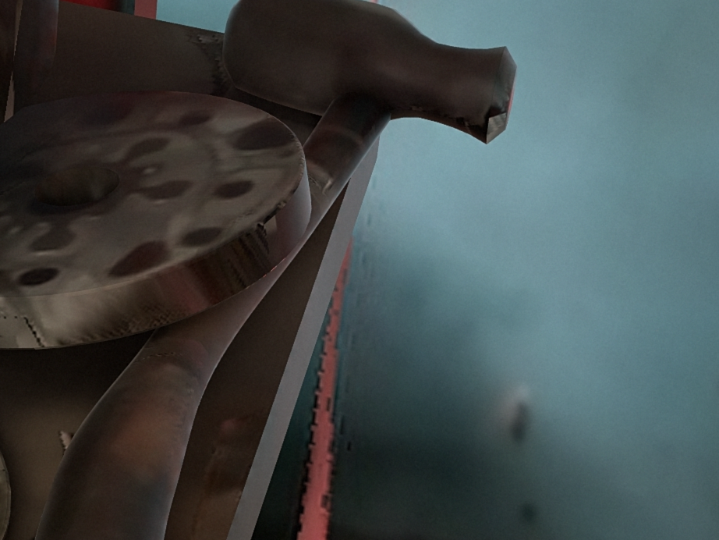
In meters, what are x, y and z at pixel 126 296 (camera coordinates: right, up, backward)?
(-0.049, -0.005, -0.521)

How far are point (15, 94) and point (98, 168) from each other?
3.0 cm

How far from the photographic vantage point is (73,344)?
0.524 meters

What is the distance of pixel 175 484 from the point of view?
49.8cm

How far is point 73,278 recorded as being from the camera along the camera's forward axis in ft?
1.718

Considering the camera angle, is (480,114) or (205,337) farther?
(480,114)

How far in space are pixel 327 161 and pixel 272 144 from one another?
0.034 meters

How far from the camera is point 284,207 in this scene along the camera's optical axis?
543mm

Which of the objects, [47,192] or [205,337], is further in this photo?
[47,192]

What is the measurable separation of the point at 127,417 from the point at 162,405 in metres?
0.011

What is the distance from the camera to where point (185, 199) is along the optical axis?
1.807 ft

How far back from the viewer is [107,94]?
0.607 metres

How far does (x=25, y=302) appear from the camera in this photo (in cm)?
51.9

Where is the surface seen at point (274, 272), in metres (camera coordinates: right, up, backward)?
(-0.020, -0.001, -0.568)

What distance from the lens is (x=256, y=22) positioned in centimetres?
63.2

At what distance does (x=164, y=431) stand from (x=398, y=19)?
17.1 centimetres

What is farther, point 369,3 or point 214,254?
point 369,3
